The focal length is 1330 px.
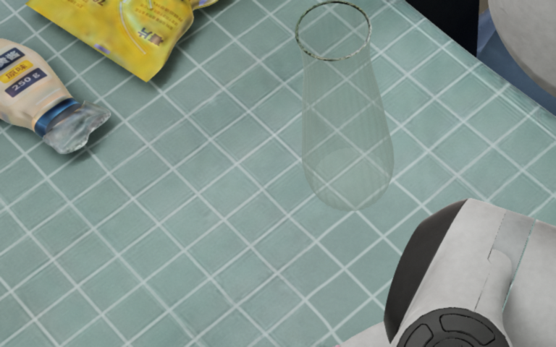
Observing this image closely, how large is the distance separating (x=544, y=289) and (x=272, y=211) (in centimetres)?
47.9

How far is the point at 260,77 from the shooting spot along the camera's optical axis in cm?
134.7

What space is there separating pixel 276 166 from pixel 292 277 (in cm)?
12.3

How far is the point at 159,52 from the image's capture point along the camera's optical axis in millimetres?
1343

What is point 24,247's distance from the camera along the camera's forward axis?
1.266 meters

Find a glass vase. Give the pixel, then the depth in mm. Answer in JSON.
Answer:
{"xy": [333, 138], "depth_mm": 1151}

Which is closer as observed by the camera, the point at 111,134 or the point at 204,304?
the point at 204,304

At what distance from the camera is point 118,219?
1.272 metres

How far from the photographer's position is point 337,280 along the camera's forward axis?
1.215 meters

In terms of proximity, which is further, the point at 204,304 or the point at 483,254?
the point at 204,304

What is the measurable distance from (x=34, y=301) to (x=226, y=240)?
188 millimetres

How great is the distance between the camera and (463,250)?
821mm

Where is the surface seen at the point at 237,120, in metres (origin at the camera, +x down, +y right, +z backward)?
(-0.053, -0.041, -1.321)

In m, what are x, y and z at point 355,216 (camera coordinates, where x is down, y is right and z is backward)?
(0.041, 0.073, -1.249)

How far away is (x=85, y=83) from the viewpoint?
1.364 meters

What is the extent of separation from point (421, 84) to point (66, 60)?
370 mm

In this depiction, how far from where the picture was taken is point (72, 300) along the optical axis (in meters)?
1.230

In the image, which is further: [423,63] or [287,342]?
[423,63]
